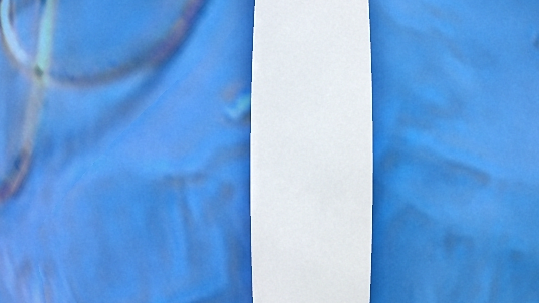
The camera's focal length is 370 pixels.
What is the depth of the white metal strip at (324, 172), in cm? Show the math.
True size ≈ 4.5 cm
Edge pixels: (251, 172), (372, 172)
Apparent size = 372 - 251 = 121 px
Depth = focal length · true size / apparent size = 370 · 4.5 / 121 = 13.8 cm
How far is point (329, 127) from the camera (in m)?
0.14
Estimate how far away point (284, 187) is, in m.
0.14
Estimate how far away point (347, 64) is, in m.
0.14
